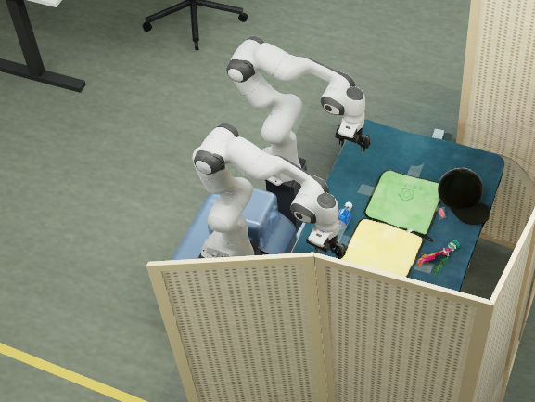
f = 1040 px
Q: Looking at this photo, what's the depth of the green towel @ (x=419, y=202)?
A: Around 14.9 ft.
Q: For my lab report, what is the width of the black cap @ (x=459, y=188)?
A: My estimate is 0.6 ft.
